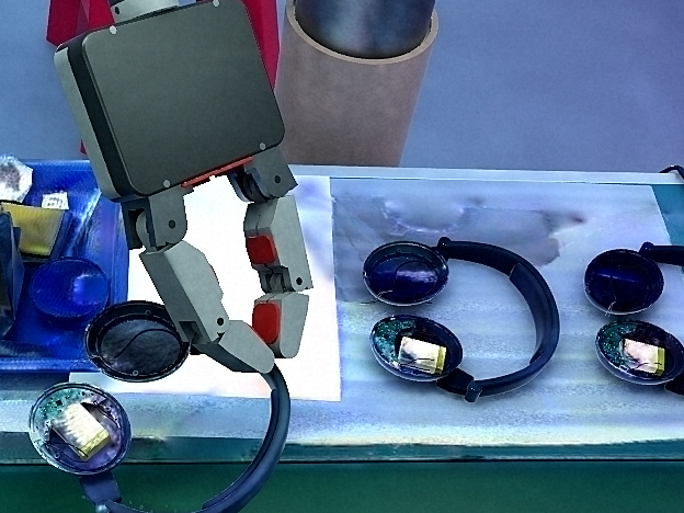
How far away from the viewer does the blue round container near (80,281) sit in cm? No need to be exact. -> 87 centimeters
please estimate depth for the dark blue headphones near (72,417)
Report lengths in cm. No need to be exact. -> 73 centimeters
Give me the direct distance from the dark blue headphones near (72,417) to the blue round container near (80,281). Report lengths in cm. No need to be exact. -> 17 centimeters
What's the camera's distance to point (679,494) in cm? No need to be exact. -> 87 centimeters
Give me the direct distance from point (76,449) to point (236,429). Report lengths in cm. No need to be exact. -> 17 centimeters
